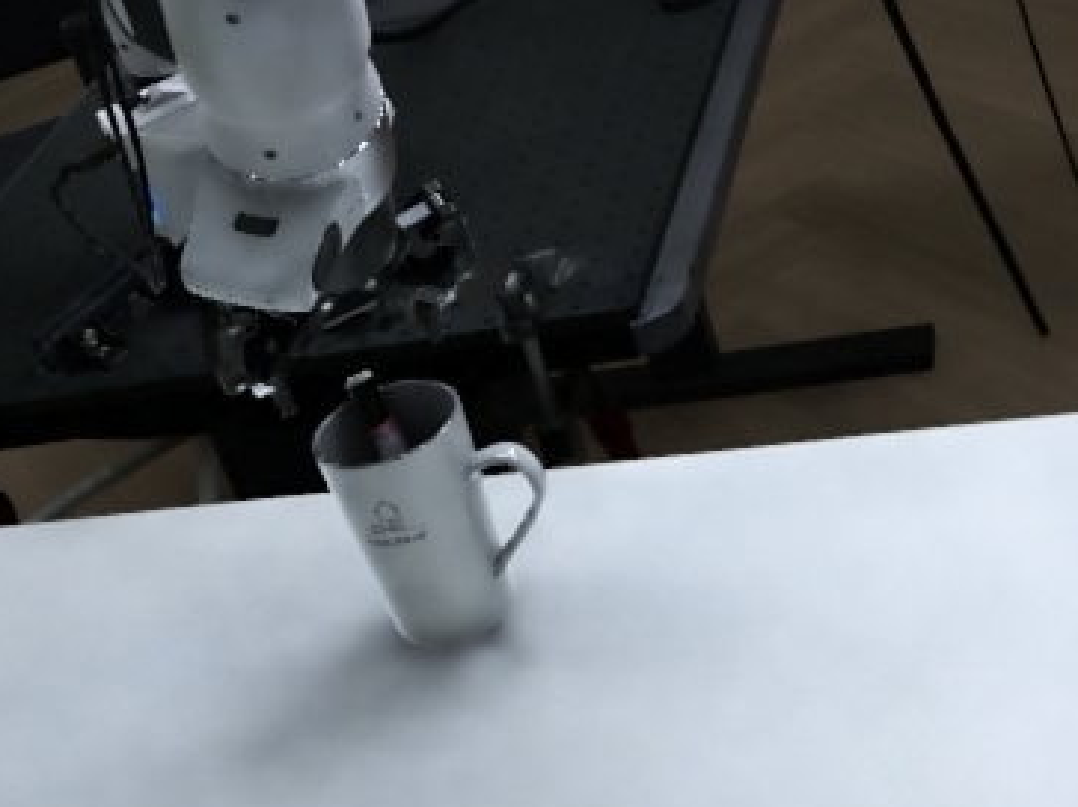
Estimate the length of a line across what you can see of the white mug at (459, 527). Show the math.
Real size ≈ 14.3 cm
Edges: (389, 386), (504, 616)
Size in pixels = sqrt((504 - 389)^2 + (616 - 386)^2) = 257 px
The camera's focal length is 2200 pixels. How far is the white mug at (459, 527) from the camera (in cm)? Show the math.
Distance = focal length * real size / size in pixels = 2200 * 14.3 / 257 = 122.4 cm
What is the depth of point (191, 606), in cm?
133.4
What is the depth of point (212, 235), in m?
1.018
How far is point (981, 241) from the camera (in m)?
2.867
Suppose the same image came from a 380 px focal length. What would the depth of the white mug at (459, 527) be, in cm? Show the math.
Distance = focal length * real size / size in pixels = 380 * 14.3 / 257 = 21.1 cm
